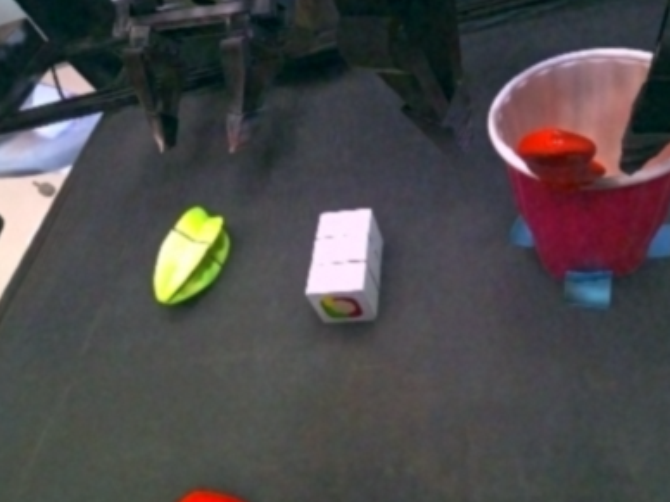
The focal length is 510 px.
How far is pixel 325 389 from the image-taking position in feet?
1.059

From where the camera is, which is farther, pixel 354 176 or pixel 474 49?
pixel 474 49

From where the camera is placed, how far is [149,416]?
1.153 feet

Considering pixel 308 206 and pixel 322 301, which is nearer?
pixel 322 301

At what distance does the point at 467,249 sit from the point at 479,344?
0.072 meters

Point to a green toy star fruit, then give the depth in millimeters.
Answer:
[202, 228], 405 millimeters

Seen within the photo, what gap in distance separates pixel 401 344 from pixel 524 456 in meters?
0.094

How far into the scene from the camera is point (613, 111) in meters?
0.284

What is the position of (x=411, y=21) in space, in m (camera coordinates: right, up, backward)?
(0.029, 0.086, -0.187)

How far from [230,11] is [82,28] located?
56.1 centimetres

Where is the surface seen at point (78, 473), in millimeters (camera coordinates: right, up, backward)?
(-163, -142, -342)

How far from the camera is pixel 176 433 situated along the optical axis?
337 mm

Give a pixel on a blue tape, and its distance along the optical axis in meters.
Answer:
[575, 283], 0.307 meters

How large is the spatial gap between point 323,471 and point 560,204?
0.192m

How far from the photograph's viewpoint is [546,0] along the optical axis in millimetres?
501

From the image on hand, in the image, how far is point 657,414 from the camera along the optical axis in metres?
0.256

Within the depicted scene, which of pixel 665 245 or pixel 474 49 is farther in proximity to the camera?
pixel 474 49

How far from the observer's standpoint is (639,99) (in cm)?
16.5

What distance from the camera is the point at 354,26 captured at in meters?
0.157

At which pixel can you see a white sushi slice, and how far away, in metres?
[360,295], 0.318 metres
